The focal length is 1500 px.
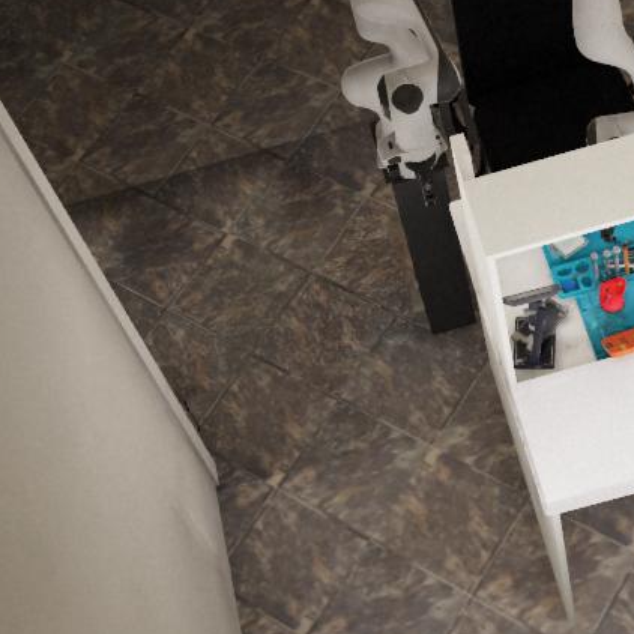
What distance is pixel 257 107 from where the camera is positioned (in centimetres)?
516.4

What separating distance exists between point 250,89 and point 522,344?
199.0cm

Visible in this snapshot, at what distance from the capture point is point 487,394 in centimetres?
443.3

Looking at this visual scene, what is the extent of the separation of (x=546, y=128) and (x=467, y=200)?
4.286 feet

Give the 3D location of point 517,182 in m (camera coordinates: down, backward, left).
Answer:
(-0.277, -3.075, -0.413)

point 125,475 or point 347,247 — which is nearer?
point 125,475

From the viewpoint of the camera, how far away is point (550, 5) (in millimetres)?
4157

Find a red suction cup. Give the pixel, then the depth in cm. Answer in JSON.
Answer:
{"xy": [606, 298], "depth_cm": 357.2}

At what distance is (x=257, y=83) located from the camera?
205.49 inches

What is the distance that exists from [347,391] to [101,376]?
4.377 feet

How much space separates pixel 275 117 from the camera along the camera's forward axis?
201.77 inches

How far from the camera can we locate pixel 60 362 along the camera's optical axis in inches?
117.87

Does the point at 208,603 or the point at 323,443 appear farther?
the point at 323,443

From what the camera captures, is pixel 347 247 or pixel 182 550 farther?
pixel 347 247

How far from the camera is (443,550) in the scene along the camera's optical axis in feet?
13.824

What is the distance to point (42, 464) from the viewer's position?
2.659 m

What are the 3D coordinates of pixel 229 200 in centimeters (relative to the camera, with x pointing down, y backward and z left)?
(-38.7, -498.4, 29.2)

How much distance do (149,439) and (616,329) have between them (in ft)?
3.799
